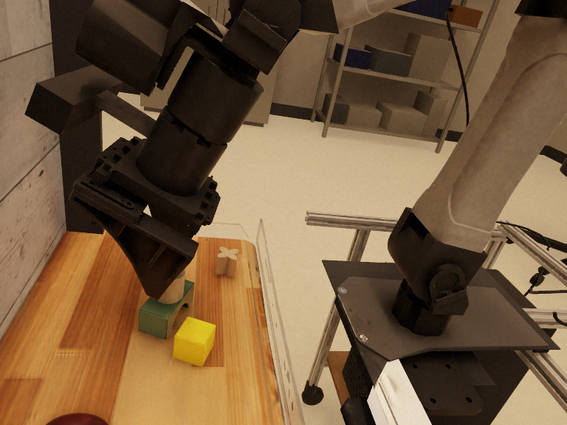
the depth at the green arch block @ 156,314?
Approx. 374 millimetres.
Is the cross shaped block @ 227,258 at less than 200 millimetres from the camera? True or false?
False.
Estimate how far from the lens the yellow cube @ 189,349 is.
Approx. 360 millimetres.
Distance between the green arch block @ 156,314 and the yellow cube @ 189,349 please
Approx. 46 millimetres.
